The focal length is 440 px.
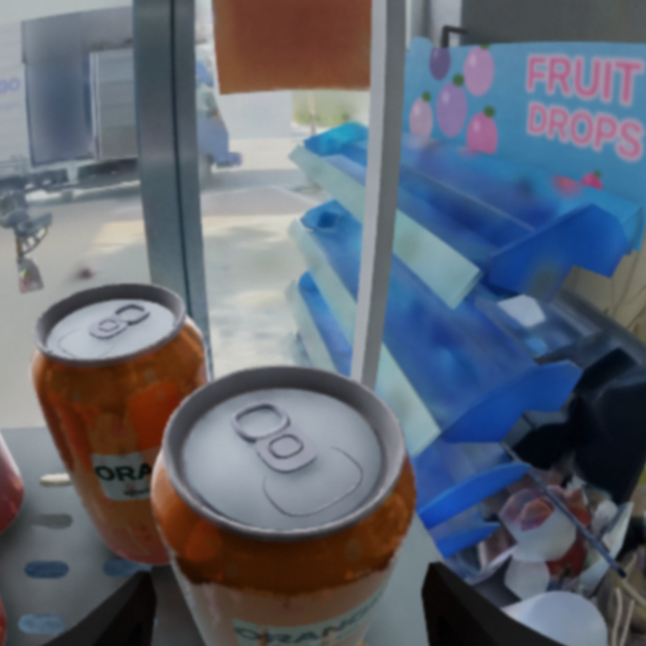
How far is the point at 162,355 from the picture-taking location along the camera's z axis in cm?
12.7

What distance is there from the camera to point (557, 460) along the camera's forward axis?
21.90 inches

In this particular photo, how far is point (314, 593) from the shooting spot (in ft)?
0.25

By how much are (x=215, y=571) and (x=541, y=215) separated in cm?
34.4

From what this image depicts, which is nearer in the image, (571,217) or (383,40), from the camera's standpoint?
(383,40)

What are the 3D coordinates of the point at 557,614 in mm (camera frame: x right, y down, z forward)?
(221, 275, 311)

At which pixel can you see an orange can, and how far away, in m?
(327, 467), 0.093 m

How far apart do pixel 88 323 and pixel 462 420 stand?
0.830ft

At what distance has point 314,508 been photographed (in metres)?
0.08

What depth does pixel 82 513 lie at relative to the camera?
184mm

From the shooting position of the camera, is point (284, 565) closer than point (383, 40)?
Yes

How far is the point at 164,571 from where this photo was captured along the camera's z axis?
0.17 meters

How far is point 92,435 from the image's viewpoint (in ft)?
0.39

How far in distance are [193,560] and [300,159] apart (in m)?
0.58

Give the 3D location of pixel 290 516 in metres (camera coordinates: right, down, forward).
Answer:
(-0.006, 0.038, 0.081)

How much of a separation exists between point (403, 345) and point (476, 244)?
137 millimetres

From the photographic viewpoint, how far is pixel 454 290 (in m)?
0.25

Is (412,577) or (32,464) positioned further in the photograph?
(32,464)
